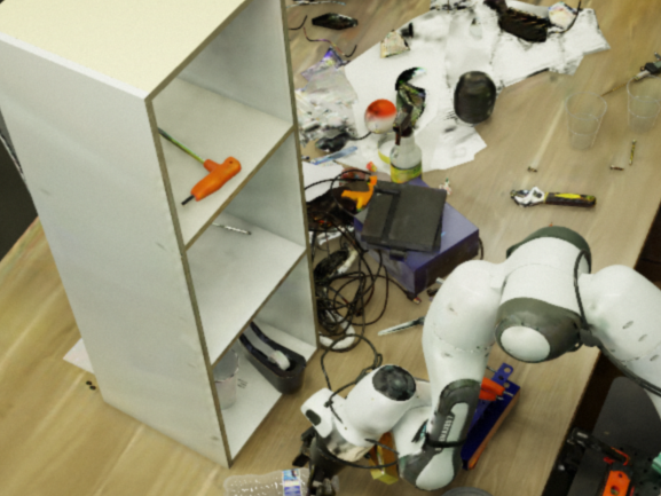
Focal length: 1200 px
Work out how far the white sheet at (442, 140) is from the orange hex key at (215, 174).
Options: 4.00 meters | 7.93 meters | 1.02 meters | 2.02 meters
1.02 meters
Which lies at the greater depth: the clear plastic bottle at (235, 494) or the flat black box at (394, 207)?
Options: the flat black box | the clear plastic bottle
the flat black box
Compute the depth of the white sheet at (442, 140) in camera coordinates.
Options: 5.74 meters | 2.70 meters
2.70 meters
